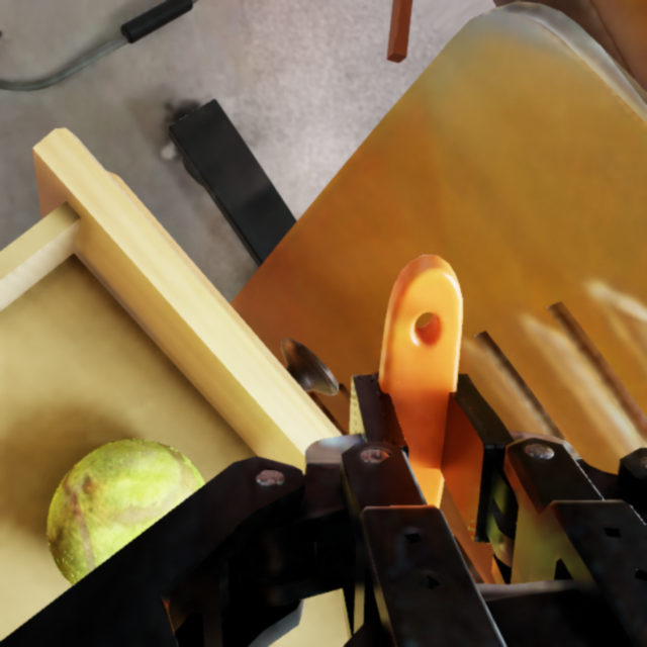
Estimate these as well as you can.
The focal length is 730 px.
Q: Quick one: how much further out is the spot at x=334, y=261 than the spot at x=513, y=468? Roughly is fine.
A: 0.23 m
Q: Compute the depth of the spot at x=631, y=330 in camera coordinates. Roughly is fine.
A: 0.27 m
Q: What's the camera's distance to the spot at x=346, y=412? Roughly is fine.
A: 0.46 m
Q: Less than 0.05 m between the lens and the spot at x=427, y=643? Yes or no?
A: no
Q: depth of the spot at x=388, y=146
Roughly is fine.
A: 0.28 m
